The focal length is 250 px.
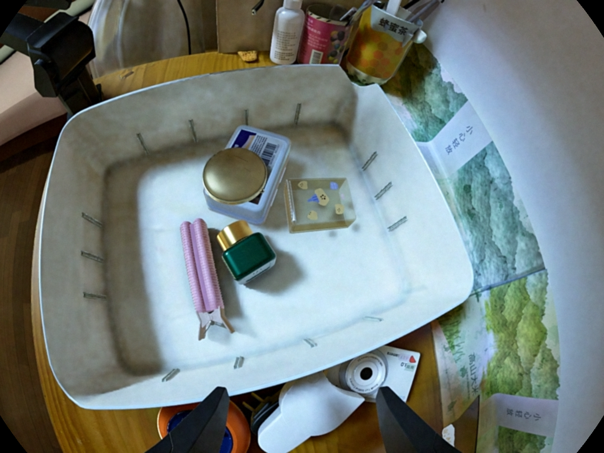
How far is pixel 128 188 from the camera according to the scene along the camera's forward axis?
225mm

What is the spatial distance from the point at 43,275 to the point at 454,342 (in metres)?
0.399

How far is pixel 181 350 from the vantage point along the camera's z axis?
0.184 m

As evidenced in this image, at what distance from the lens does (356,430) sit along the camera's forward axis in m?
0.182

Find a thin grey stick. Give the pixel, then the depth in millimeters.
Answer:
[424, 11], 224 millimeters

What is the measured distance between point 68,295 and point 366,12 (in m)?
0.458

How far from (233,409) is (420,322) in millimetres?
158

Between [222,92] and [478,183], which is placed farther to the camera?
[478,183]

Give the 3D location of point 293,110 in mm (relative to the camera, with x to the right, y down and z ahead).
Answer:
(-10, -134, 262)

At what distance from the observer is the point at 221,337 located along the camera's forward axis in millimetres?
195

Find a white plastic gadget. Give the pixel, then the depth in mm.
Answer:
(323, 413), 149 mm

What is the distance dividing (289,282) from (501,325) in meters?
0.275

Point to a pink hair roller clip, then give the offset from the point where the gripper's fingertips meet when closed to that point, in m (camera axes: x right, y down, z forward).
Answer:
[205, 284], offset (-0.080, -0.028, 0.098)

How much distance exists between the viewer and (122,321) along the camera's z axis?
0.590 feet

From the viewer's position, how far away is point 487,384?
21.3 centimetres

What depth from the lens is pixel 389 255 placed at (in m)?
0.250

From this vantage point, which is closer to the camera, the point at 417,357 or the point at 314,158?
the point at 417,357

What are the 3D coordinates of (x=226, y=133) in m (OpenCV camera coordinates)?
(-0.088, -0.108, 0.262)

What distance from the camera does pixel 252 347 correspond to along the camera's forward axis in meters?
0.197

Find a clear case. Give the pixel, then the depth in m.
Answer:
(321, 203), 0.223 m

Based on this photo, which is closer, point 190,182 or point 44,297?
point 44,297

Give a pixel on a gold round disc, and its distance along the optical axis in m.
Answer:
[230, 180], 0.192 m

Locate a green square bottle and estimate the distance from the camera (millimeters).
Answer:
(247, 251), 186 millimeters
